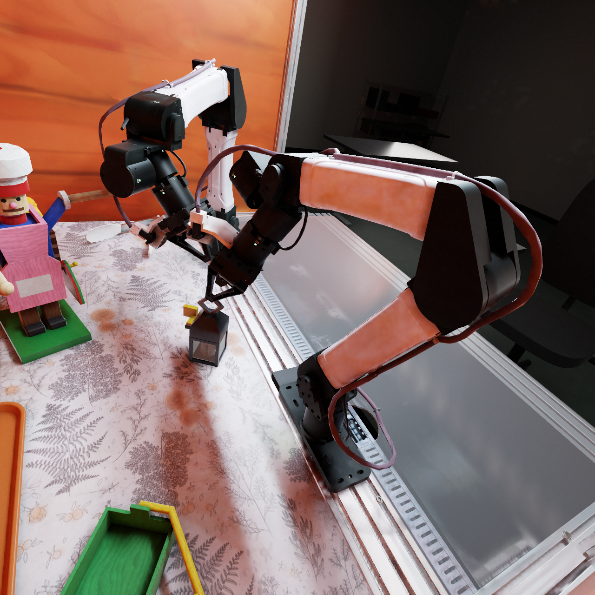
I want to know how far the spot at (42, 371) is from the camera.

60 centimeters.

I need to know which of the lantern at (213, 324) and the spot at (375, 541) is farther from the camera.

The lantern at (213, 324).

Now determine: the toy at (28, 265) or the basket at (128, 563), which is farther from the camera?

The toy.

